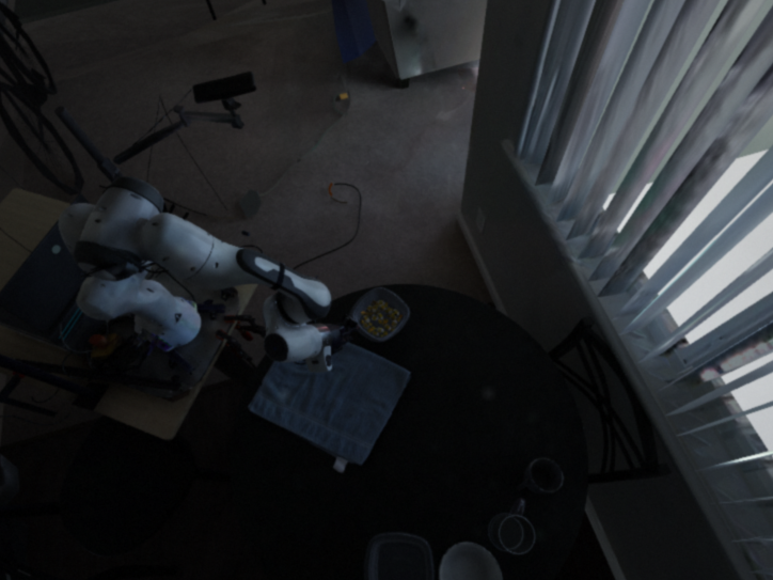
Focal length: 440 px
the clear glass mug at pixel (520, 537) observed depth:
1.20 m
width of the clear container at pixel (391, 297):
0.18 m
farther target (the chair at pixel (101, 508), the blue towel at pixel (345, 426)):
the chair
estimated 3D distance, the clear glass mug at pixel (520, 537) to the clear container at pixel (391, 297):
0.80 m
